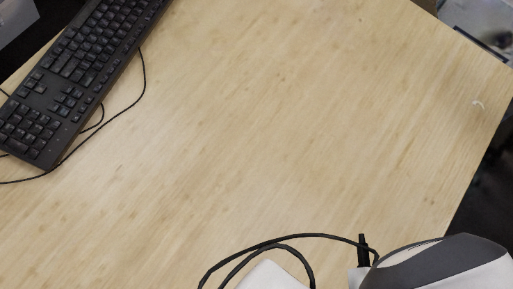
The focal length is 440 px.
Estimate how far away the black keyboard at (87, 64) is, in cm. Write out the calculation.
Actual span ≈ 12.7 cm
Edges: (56, 39), (113, 85)
Span in the image = √((113 - 56)² + (85 - 39)²) = 73 px
Depth = focal length · actual span / span in the image = 440 · 12.7 / 73 = 76.5 cm
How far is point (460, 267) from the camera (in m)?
0.288
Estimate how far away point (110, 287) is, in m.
0.646
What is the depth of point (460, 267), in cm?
28.7
